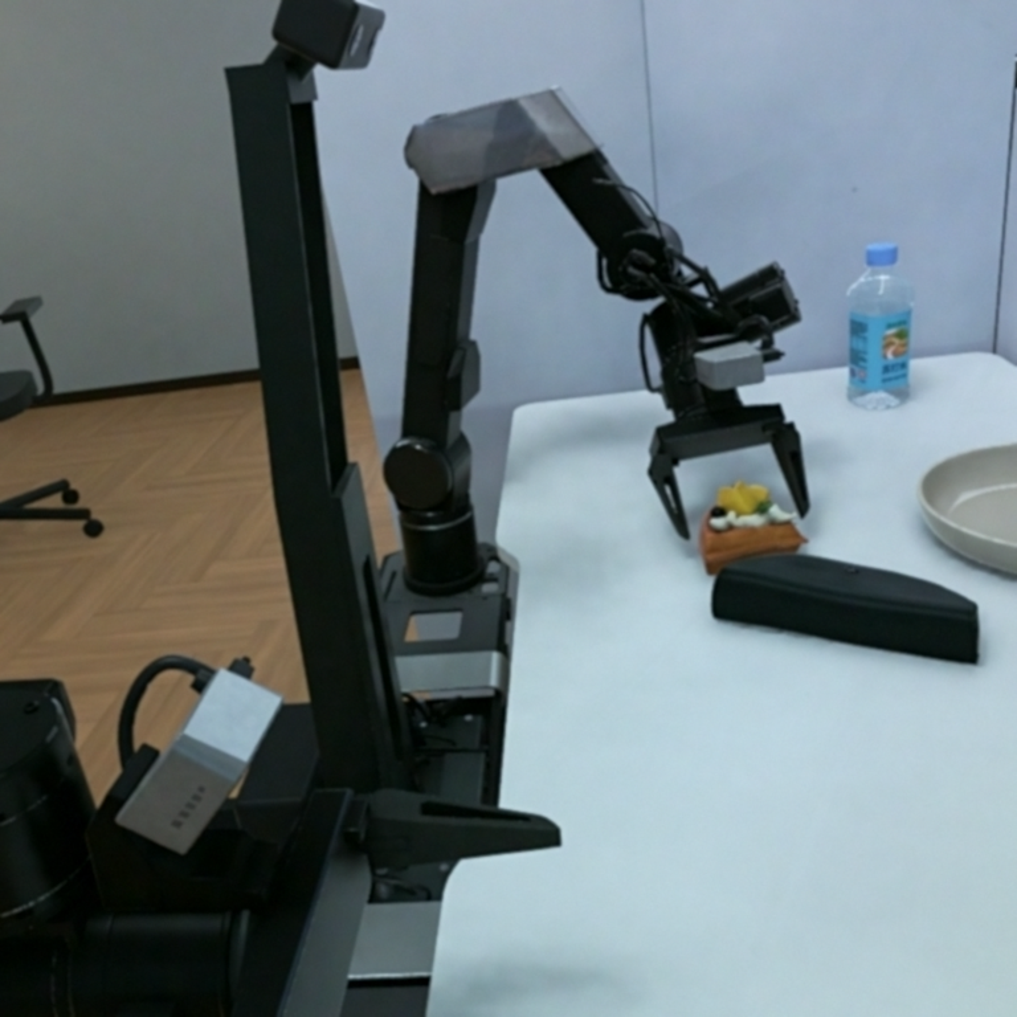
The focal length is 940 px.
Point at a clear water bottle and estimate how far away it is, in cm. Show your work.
Position in the image: (882, 340)
Edge pixels: (879, 410), (881, 266)
Apparent size = √((881 − 879)² + (410 − 266)²) = 144 px
Physical size ≈ 15.3 cm
Depth = focal length × physical size ÷ apparent size = 940 × 15.3 ÷ 144 = 99.9 cm
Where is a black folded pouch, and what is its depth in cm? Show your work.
Position in the image: (866, 613)
Edge pixels: (715, 577), (979, 628)
Apparent size = √((979 − 715)² + (628 − 577)²) = 269 px
Physical size ≈ 17.2 cm
Depth = focal length × physical size ÷ apparent size = 940 × 17.2 ÷ 269 = 60.1 cm
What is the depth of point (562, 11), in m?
1.043
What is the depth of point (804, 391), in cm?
111.8
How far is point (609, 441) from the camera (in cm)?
105.6
